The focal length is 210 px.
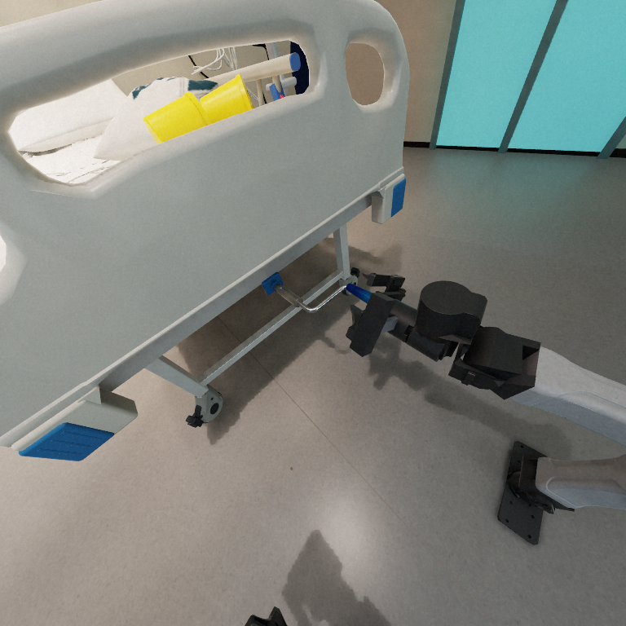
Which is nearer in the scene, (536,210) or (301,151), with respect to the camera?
(301,151)

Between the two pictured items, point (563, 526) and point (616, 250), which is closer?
point (563, 526)

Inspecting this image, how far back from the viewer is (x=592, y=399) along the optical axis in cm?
23.0

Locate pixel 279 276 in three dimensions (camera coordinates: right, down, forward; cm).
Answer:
(-8.7, -9.3, 55.2)

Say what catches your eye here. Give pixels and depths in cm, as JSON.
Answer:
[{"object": "white hospital bed", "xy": [88, 300], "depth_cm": 28.1}, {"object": "blue handled bed crank", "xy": [364, 293], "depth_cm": 43.8}]

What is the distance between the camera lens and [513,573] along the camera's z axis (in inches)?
17.92

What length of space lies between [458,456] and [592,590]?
0.902 ft

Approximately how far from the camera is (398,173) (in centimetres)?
59.9

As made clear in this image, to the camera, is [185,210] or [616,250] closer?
[185,210]

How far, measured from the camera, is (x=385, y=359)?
80.6cm

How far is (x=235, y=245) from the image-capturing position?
0.38 metres

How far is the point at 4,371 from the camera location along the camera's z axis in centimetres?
26.3

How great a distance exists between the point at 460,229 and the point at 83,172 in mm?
1822

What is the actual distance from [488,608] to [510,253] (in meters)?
1.20

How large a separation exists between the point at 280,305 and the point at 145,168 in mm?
842

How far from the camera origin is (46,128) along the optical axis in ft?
3.84

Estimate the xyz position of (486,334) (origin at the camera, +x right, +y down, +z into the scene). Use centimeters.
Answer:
(23.5, 2.9, 29.1)

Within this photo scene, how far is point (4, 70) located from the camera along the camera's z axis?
176 mm
